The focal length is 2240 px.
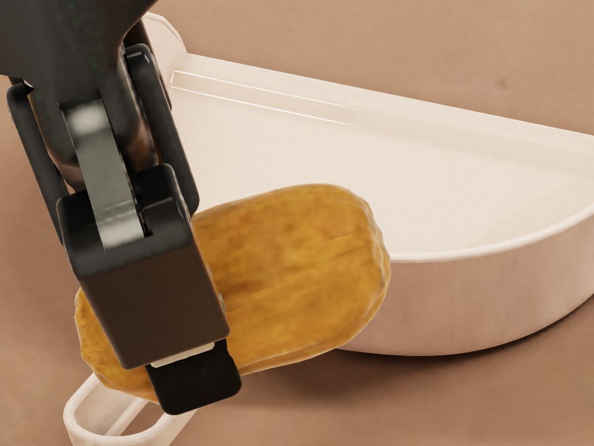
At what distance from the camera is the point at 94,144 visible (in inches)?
19.47

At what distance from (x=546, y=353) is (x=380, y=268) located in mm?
236

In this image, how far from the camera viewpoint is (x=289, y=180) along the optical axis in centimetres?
87.3

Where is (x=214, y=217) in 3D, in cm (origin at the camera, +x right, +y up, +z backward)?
(-2.1, 0.1, -57.8)

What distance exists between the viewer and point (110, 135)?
49.5cm

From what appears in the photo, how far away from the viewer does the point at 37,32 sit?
1.571 feet

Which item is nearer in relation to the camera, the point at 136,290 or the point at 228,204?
the point at 136,290

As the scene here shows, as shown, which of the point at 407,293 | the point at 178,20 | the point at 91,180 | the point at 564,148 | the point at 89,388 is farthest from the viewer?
the point at 178,20

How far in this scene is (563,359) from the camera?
0.79m

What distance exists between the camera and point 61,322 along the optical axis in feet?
2.69

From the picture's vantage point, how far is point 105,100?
0.49 m

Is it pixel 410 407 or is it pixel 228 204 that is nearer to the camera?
pixel 228 204

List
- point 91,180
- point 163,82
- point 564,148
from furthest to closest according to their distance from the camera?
point 564,148 > point 163,82 > point 91,180

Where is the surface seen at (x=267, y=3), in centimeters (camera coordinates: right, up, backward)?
(-1.3, 9.5, -97.0)

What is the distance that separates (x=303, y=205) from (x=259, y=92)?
344 mm

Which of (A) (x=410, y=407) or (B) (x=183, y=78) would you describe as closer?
(A) (x=410, y=407)

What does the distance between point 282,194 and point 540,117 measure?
34.1cm

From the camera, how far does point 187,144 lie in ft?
2.93

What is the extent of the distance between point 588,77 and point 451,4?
0.252ft

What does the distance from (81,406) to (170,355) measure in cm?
15.0

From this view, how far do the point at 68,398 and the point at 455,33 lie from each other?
258 millimetres

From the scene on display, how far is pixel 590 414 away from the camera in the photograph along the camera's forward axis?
0.77 metres

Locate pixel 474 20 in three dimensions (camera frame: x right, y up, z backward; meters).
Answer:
(0.075, 0.086, -0.953)
